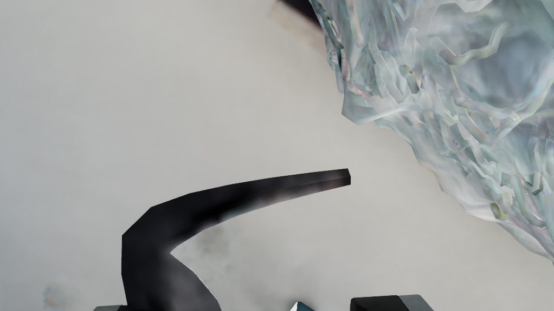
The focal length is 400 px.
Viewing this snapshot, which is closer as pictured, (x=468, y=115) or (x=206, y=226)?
(x=206, y=226)

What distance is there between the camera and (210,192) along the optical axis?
0.277 feet

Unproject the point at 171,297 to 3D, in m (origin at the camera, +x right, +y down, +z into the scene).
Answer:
(-0.021, 0.029, 0.080)

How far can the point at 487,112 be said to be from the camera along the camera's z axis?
123 mm

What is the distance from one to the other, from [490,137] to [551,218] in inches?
1.34

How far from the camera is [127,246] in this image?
8.0 centimetres

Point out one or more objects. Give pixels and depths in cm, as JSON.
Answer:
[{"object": "curved bent strip", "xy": [162, 280], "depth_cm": 8.0}]

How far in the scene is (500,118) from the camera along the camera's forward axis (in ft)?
0.399

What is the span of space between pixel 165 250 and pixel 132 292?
1.1 centimetres

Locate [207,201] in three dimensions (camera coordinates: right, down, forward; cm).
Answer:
(-1.5, 1.0, 8.3)

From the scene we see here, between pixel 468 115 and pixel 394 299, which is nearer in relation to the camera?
pixel 394 299

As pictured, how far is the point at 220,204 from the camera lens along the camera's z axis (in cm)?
8.4

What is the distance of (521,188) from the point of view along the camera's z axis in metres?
0.139

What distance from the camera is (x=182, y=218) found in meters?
0.082

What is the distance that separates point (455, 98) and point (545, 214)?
49 mm

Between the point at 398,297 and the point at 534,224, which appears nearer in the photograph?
the point at 398,297

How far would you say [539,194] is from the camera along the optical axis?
135 mm
